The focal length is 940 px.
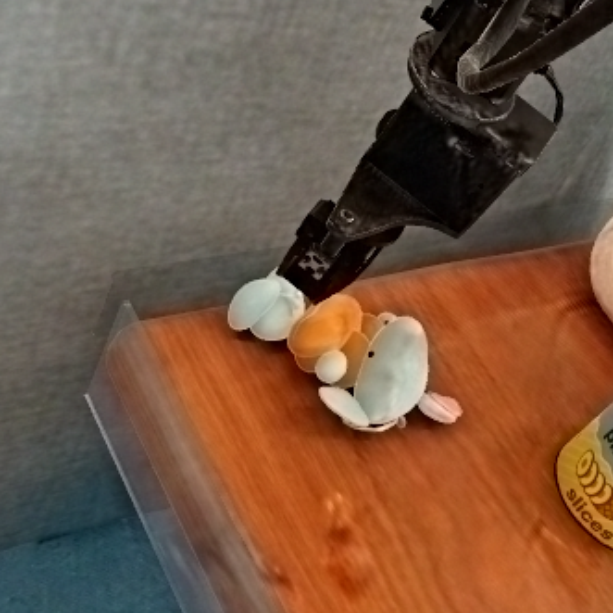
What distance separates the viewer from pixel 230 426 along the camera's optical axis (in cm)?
39.9

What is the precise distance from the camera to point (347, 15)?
0.431 meters

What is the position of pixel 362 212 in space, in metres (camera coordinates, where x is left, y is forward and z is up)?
(-0.019, 0.329, 0.033)

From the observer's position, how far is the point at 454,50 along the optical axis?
301 millimetres

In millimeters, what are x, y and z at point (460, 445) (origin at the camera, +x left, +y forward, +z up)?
(-72, 445, -65)

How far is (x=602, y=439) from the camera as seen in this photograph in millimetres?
429

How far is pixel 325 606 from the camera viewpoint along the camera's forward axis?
1.188ft

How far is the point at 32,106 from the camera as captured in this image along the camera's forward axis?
354 millimetres

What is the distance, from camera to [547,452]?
46.4cm

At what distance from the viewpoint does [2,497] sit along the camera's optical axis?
1.576 ft

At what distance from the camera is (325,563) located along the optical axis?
1.227 feet

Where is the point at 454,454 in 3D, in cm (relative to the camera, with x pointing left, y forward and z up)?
(-6.8, 43.9, -6.9)
